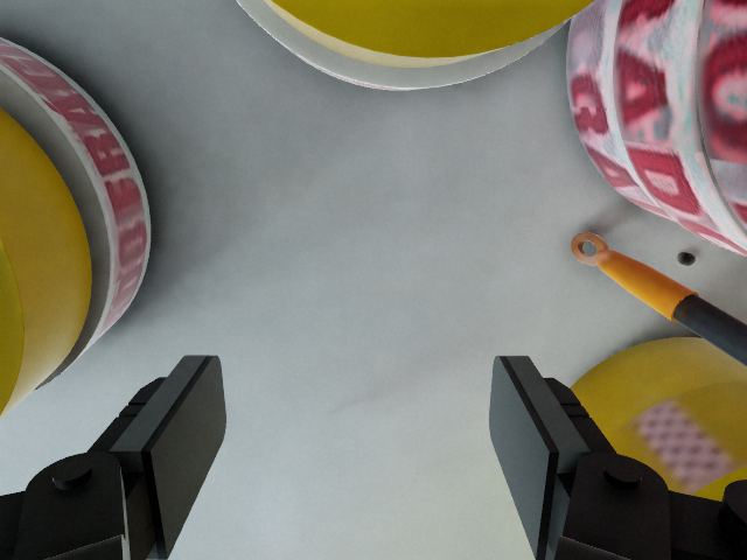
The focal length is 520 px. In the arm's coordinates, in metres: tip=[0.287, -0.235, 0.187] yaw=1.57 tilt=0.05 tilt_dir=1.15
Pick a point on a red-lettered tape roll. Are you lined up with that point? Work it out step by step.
Red-lettered tape roll: at (118, 198)
Going straight down, the gripper lands at: (353, 252)
Gap right in the picture ≈ -0.086 m
Gap up in the picture ≈ 0.029 m
Picture right, in the arm's axes = (cos(yaw), sin(yaw)) = (cos(1.57), sin(1.57)) = (0.001, 1.000)
Picture up, in the arm's axes = (-sin(yaw), cos(yaw)) = (-1.000, 0.001)
Move = gap right * picture right + gap up * picture up = -0.086 * (0.001, 1.000) + 0.029 * (-1.000, 0.001) = (-0.029, -0.086) m
New position = tip + move = (0.287, -0.235) + (-0.029, -0.086) = (0.258, -0.321) m
Length of the move = sqrt((-0.029)^2 + (-0.086)^2) = 0.091 m
Lined up (within 0.02 m)? 0.091 >= 0.02, so no
